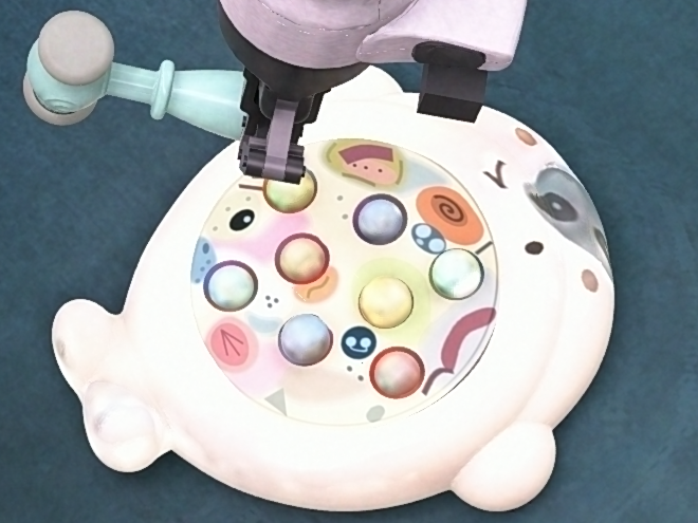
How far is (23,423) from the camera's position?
100.49 inches

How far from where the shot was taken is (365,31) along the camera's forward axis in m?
2.233

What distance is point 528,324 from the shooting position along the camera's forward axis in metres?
2.499

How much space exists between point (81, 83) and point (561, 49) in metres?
0.296

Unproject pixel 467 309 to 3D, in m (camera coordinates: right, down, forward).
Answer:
(0.055, 0.022, 2.501)

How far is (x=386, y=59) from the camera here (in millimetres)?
2265

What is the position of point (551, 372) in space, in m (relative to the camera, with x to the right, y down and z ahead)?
(0.094, 0.051, 2.506)

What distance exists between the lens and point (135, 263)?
2.576 meters

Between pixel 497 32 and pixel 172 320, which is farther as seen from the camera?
pixel 172 320

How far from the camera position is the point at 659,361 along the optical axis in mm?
2537

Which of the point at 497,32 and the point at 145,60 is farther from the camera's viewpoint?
the point at 145,60

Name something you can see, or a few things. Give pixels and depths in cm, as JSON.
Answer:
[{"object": "green toy hammer", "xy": [212, 105], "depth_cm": 242.9}, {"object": "white animal toy", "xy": [386, 376], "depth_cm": 248.6}]

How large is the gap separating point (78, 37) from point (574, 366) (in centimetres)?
29.0

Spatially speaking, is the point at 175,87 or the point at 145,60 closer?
the point at 175,87

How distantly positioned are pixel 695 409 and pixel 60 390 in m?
0.298

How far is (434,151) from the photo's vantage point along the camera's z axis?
2529 millimetres

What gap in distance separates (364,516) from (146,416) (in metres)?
0.114

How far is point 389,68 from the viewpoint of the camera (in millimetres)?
2600
